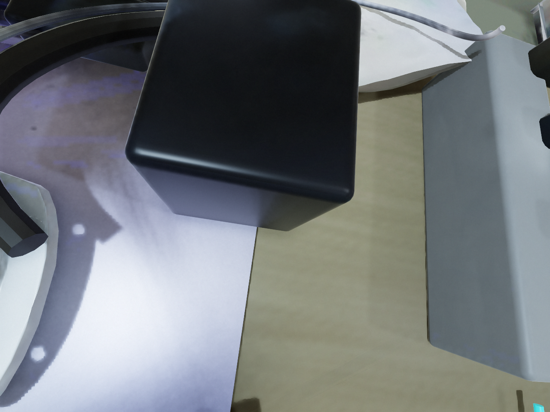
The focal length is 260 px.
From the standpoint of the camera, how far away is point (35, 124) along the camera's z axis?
0.199 m

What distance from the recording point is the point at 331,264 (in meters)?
0.234

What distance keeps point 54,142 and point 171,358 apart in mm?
185

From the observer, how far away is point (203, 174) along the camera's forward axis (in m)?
0.105

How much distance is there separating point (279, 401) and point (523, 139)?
0.921 feet

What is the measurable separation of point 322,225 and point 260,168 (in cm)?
14.5

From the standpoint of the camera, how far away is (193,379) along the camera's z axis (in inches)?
7.20

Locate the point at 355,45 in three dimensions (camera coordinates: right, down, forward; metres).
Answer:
(0.042, -0.085, 0.136)

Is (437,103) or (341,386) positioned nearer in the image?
(341,386)

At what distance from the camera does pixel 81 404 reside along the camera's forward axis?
167 millimetres

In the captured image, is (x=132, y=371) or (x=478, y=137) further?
(x=478, y=137)

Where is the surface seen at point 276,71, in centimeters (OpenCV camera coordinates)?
(0.1, -6.3, 12.1)

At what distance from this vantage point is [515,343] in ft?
0.553

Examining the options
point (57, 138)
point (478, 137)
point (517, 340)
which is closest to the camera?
point (517, 340)

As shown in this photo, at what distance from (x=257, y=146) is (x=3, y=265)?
0.156m

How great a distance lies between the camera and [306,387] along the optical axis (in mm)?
207

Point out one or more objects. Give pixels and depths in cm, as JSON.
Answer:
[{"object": "black box", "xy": [287, 127], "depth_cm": 11.6}]

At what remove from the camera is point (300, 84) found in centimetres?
12.2
